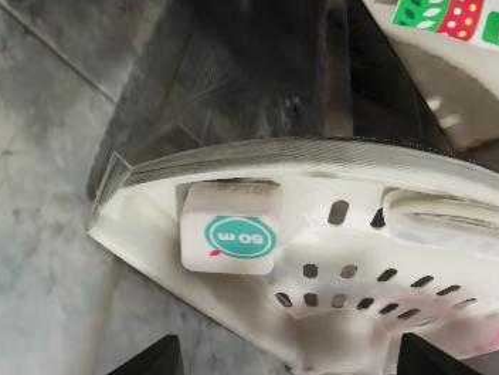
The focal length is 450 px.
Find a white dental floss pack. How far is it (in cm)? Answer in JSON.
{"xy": [214, 229], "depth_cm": 17.4}
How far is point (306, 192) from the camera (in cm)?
18.3
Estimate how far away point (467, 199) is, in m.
0.165
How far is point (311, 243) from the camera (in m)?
0.209
